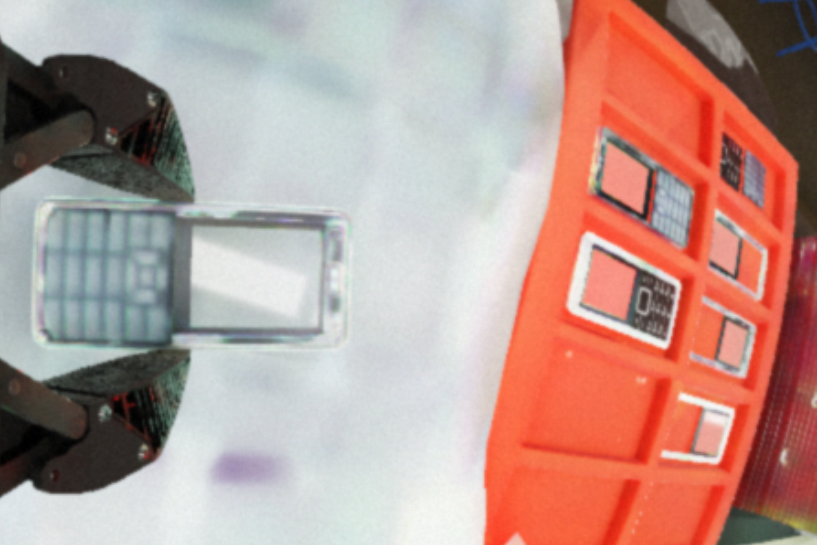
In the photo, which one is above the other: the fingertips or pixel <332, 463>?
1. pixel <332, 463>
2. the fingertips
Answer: 2
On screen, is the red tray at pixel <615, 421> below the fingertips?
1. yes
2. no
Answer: 1
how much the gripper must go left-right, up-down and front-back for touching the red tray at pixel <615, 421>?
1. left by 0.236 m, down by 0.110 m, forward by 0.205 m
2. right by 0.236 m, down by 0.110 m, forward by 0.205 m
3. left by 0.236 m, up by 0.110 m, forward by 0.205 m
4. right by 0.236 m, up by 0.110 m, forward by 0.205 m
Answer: 2
